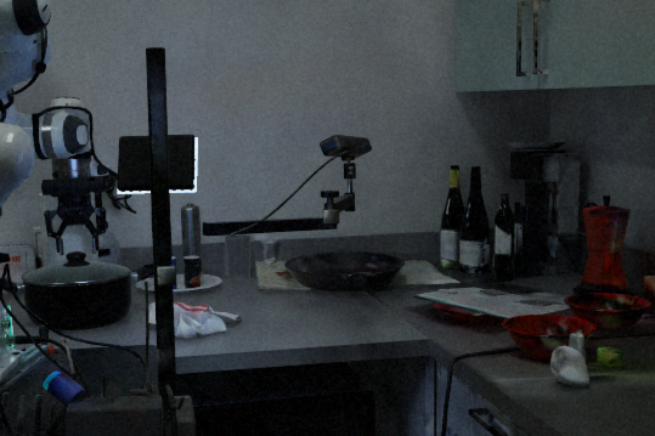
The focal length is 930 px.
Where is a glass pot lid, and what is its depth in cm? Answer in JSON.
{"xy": [92, 273], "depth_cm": 204.9}
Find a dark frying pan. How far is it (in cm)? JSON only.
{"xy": [334, 266], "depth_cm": 258.0}
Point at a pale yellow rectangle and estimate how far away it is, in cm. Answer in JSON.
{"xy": [265, 271], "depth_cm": 255.3}
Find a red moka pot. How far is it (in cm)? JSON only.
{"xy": [603, 253], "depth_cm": 205.9}
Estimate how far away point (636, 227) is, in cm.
226.8
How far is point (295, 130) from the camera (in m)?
2.576
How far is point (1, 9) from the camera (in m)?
1.579
